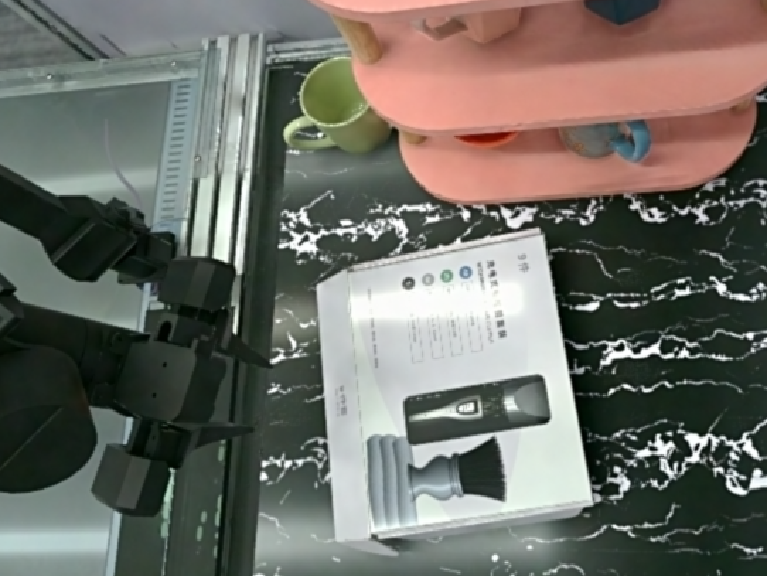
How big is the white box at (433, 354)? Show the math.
Real span: about 28.1 cm
Edges: (415, 253), (466, 533)
Apparent span = sqrt((466 - 415)^2 + (533 - 253)^2) = 285 px
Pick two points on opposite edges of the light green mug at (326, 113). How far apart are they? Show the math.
Real span: about 10.0 cm
Edges: (305, 78), (350, 152)
Apparent span = sqrt((350 - 305)^2 + (152 - 78)^2) = 87 px
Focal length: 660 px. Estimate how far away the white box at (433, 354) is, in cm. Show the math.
Distance from the camera = focal length * real span / apparent span = 660 * 28.1 / 285 = 65.1 cm
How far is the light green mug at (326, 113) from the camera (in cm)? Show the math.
Distance from the camera = focal length * real span / apparent span = 660 * 10.0 / 87 = 75.9 cm
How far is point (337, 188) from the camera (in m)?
0.814
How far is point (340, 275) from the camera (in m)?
0.717
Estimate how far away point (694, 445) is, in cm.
66.7
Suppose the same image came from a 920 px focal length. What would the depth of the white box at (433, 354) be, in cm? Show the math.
Distance from the camera = focal length * real span / apparent span = 920 * 28.1 / 285 = 90.7 cm
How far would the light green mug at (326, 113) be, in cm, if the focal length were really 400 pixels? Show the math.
Distance from the camera = focal length * real span / apparent span = 400 * 10.0 / 87 = 46.0 cm
